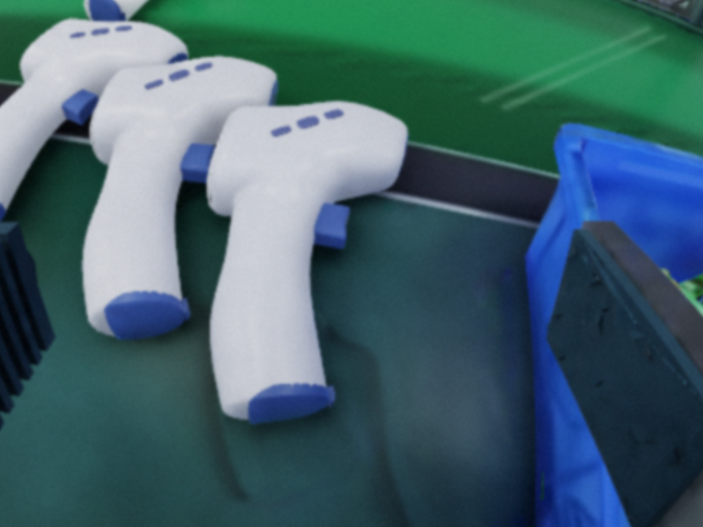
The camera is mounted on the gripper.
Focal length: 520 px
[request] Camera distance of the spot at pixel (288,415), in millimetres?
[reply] around 184 mm
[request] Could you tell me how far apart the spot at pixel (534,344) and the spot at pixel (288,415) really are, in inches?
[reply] around 4.4 in
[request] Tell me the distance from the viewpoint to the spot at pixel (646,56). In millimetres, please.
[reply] around 408 mm
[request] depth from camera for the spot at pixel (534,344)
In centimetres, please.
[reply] around 21.9 cm
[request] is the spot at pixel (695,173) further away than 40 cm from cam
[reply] no
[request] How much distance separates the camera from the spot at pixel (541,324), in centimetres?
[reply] around 21.4 cm
